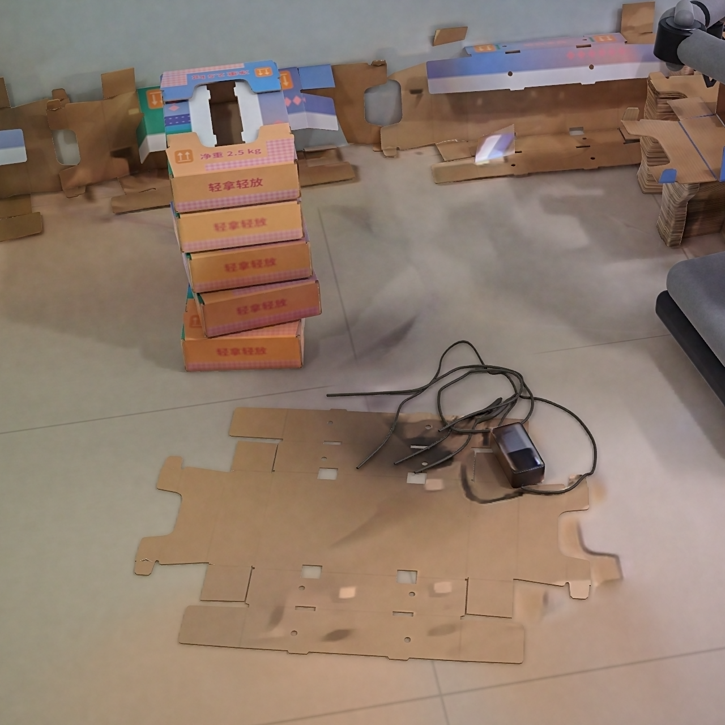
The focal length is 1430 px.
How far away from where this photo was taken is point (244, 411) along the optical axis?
115.62 inches

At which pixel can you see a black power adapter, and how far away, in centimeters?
(516, 439), 278.5 centimeters

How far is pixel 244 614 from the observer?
2.543 meters

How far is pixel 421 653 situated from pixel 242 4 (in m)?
1.663

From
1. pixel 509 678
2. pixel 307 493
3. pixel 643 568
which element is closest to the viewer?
pixel 509 678

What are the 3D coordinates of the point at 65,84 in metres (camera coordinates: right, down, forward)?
(-0.711, -0.666, 3.426)

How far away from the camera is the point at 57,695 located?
243.5 centimetres

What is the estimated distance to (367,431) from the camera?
287.8 centimetres

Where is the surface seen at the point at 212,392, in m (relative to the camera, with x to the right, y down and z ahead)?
(-0.314, 0.062, 2.991)

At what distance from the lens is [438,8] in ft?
11.352

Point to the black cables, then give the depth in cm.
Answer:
(500, 369), 298.9 cm

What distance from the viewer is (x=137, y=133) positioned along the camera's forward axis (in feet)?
11.397

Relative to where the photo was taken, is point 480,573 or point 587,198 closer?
point 480,573

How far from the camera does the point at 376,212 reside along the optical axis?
11.315 ft

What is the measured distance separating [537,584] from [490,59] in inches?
57.12

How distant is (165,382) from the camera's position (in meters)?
3.021

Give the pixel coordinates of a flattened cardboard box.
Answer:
(405,534)

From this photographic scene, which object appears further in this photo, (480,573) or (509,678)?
(480,573)

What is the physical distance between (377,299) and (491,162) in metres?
0.588

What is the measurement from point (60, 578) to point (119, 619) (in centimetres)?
15.7
